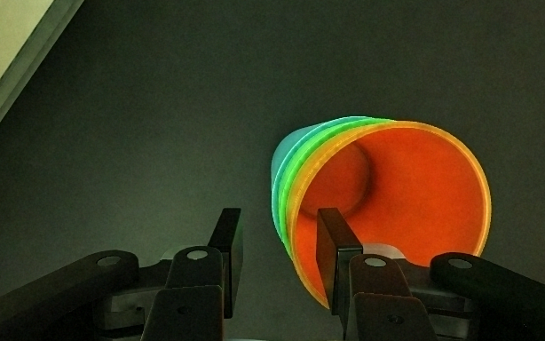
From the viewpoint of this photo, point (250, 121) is 242mm away.
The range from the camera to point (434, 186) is 163mm.
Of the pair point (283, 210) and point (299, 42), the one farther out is point (299, 42).
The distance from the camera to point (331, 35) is 238mm.
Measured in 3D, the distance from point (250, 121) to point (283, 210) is 108mm.
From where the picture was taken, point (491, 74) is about 261mm away.
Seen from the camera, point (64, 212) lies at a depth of 235mm.
